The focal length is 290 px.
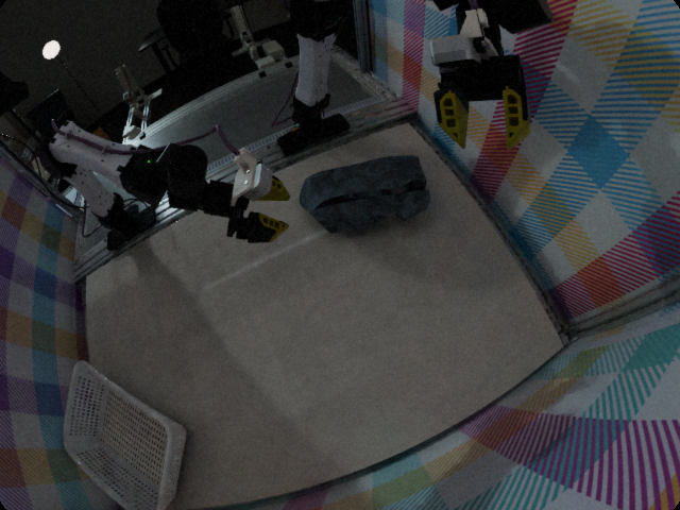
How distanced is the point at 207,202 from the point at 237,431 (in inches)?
17.02

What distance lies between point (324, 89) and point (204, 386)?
27.45 inches

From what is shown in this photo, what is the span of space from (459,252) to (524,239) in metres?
0.18

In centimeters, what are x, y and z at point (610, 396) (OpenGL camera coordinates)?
(30.0, -15.7, -19.2)

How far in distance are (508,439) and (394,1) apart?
94.7 centimetres

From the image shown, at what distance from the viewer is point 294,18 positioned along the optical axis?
380 mm

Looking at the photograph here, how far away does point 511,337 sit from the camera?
487 mm

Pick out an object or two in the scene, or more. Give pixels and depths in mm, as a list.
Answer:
- white plastic basket (80, 442): 400 mm

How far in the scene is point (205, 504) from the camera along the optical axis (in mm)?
400

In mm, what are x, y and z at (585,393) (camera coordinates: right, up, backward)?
(313, -177, -243)

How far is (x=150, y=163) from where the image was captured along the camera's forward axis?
1.197 feet

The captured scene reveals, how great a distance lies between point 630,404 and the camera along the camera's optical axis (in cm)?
15.0

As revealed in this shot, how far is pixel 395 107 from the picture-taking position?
2.612ft

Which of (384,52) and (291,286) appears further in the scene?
(384,52)

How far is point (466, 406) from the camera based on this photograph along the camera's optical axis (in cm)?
44.7

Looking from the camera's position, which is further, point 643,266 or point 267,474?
point 267,474

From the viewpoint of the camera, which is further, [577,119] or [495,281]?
[495,281]

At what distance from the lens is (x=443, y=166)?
672 mm
